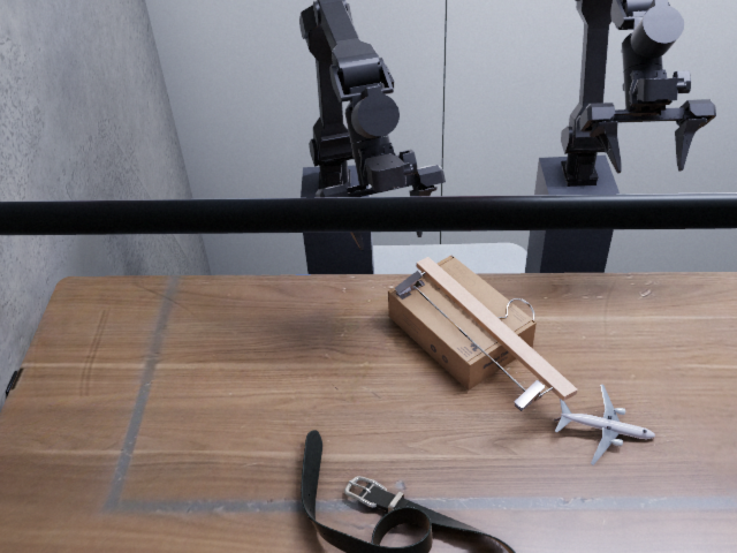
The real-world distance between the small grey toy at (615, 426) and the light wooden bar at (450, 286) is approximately 0.34 m.
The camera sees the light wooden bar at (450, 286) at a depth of 1.35 m.
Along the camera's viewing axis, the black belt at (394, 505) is 1.13 m out.
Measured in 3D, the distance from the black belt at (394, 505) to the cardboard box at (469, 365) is 0.25 m.
